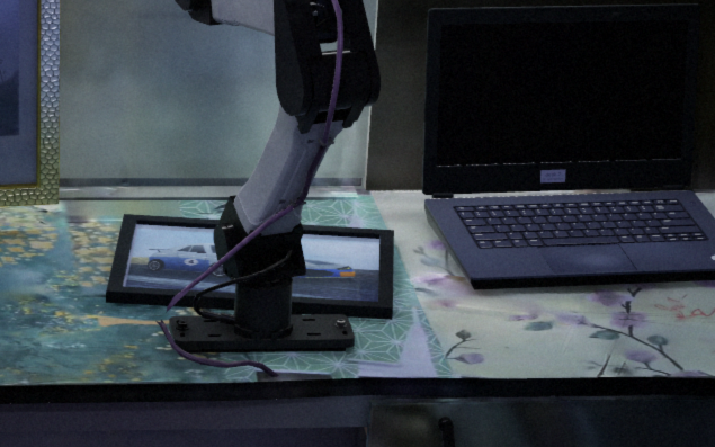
[request] What's the camera's distance to the black laptop seen at (503, 123)?
(1) 204 cm
(2) 391 cm
[reply] 2
[request] Please report the distance between the lens and point (515, 396).
(1) 352 cm
(2) 606 cm
[reply] 1
[request] Give the depth of point (497, 69) relative to the camera.
(1) 613 cm
(2) 964 cm
(3) 389 cm
[reply] 3
[request] If I'm looking through this camera, how far away is point (578, 354)?
(1) 358 cm
(2) 217 cm
(3) 79 cm
(4) 131 cm
[reply] 1
[request] Is the gap between the camera and point (404, 76) smaller than 200 cm?
(1) No
(2) Yes
[reply] 1
